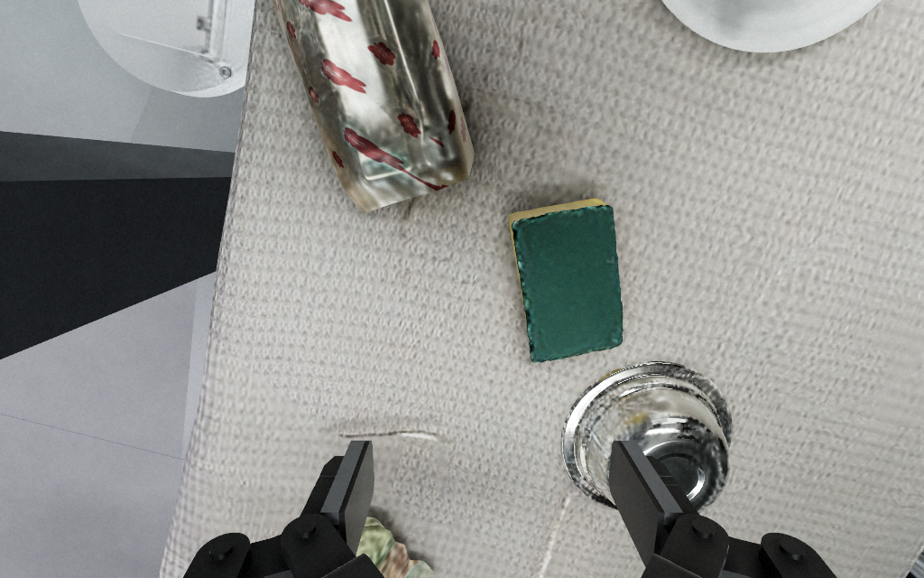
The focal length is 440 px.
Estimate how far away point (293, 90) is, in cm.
27.2
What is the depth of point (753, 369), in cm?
32.7
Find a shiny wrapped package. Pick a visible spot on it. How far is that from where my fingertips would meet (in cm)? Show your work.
Where the fingertips would meet: pixel (490, 452), depth ≈ 16.3 cm
Shiny wrapped package: pixel (416, 141), depth ≈ 24.7 cm
Forward = object depth - fingertip depth = 24.7 - 16.3 = 8.4 cm
Right of the fingertips ≈ -3.6 cm
Down from the fingertips ≈ -14.4 cm
Total distance = √(forward² + right² + down²) = √(8.4² + (-3.6)² + (-14.4)²) = 17.1 cm
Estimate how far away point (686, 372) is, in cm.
32.3
